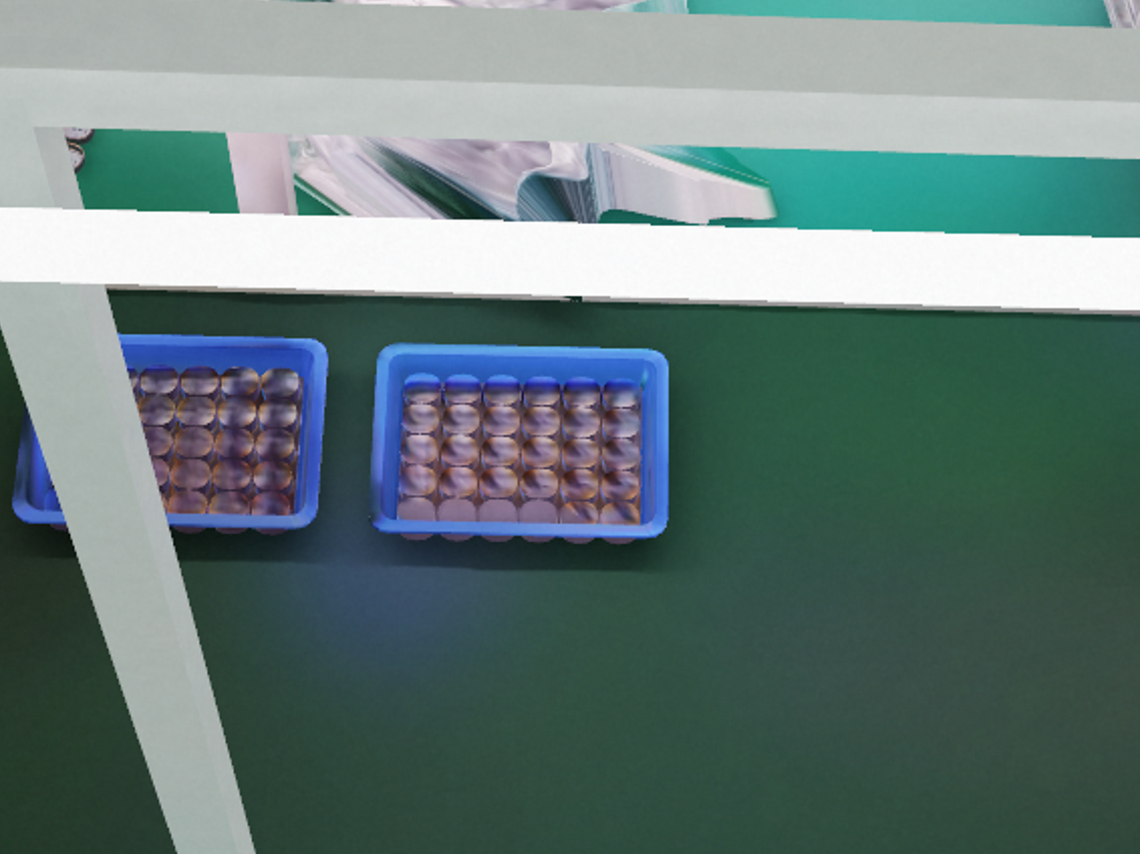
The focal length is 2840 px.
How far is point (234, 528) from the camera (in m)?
2.18
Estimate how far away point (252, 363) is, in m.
2.24
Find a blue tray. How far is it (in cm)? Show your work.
Pixel: (599, 369)
Opposite edges: (372, 437), (668, 444)
Apparent size = sqrt((668 - 372)^2 + (444 - 437)^2) = 296 px
Physical size ≈ 22.8 cm
Distance = focal length * physical size / apparent size = 2840 * 22.8 / 296 = 218.8 cm
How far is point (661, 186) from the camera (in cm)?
225.9
